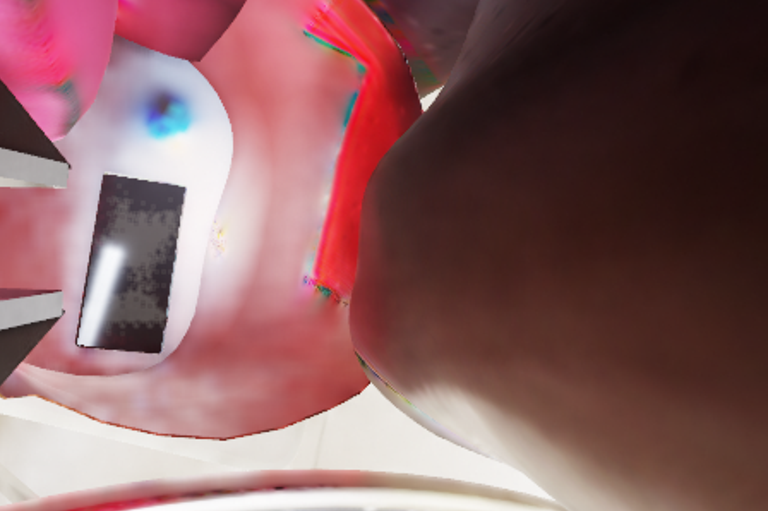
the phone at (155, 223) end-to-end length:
137 millimeters
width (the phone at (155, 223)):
66 millimeters
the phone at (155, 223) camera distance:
512 millimeters
